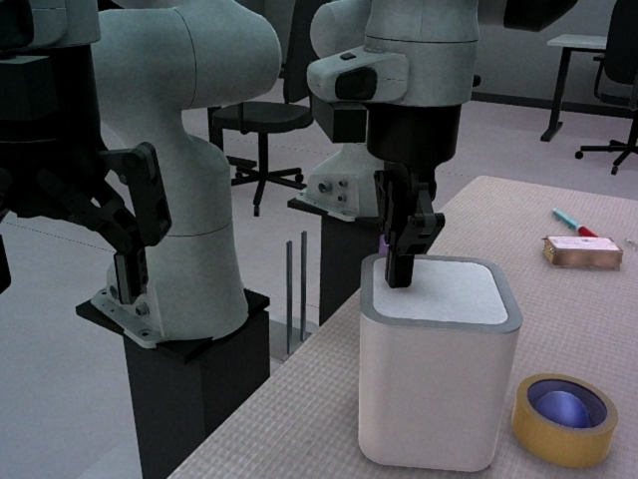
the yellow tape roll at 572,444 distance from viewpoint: 55.6 centimeters
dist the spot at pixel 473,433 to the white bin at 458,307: 11.8 centimeters
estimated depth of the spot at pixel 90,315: 78.4 centimeters
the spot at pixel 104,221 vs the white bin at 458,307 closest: the spot at pixel 104,221
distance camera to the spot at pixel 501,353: 49.4 centimeters
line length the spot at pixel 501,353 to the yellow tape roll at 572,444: 14.5 centimeters
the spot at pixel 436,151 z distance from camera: 46.2 centimeters
